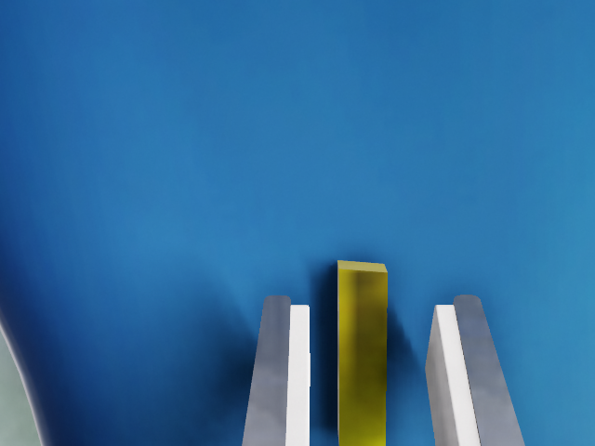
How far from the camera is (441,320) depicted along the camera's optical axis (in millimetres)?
116

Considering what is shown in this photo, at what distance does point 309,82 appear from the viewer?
12.8 cm

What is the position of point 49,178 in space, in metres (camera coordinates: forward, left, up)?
(0.133, 0.045, 0.008)

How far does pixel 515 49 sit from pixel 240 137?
0.05m

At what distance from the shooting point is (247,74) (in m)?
0.13

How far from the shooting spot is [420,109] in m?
0.13

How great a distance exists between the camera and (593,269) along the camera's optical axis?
0.14 meters

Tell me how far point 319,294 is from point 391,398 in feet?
0.08

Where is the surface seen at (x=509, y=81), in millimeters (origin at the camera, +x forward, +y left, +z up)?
(128, -38, 25)

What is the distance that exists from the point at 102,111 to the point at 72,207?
0.02 metres

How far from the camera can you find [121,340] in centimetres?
13.9

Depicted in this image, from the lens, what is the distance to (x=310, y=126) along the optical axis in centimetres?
13.0

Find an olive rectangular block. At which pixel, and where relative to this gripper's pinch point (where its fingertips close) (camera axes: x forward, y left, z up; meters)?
(353, 356), offset (0.007, 0.002, -0.005)

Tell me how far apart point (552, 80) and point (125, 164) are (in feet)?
0.26

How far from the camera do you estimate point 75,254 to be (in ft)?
0.45
